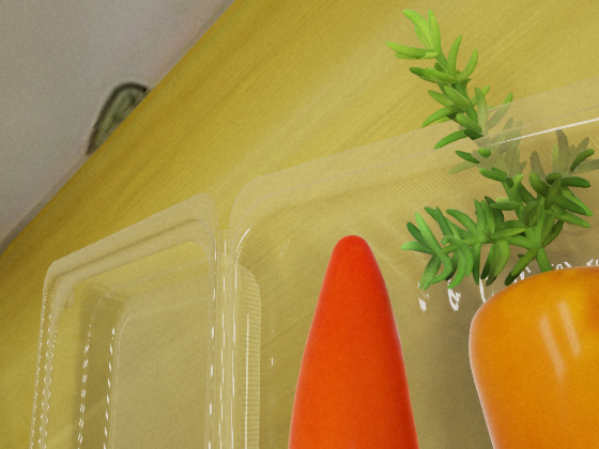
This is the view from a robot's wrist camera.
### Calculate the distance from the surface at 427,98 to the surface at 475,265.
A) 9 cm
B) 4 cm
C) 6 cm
A

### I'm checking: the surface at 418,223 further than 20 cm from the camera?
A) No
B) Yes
A

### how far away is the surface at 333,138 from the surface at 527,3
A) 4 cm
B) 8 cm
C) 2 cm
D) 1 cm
B

